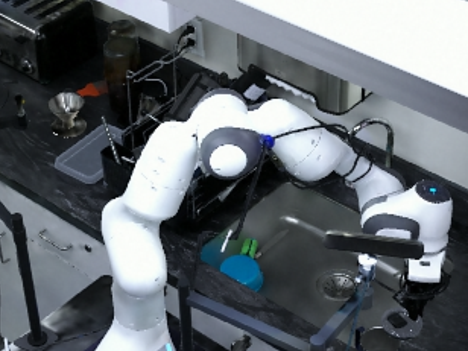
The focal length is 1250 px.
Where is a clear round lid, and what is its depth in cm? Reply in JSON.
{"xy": [397, 319], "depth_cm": 270.9}
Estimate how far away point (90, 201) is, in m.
3.299
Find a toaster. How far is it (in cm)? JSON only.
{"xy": [37, 18], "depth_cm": 365.5}
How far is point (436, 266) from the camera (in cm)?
253.4
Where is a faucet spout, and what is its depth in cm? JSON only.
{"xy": [369, 120], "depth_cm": 300.2}
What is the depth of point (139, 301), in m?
2.581
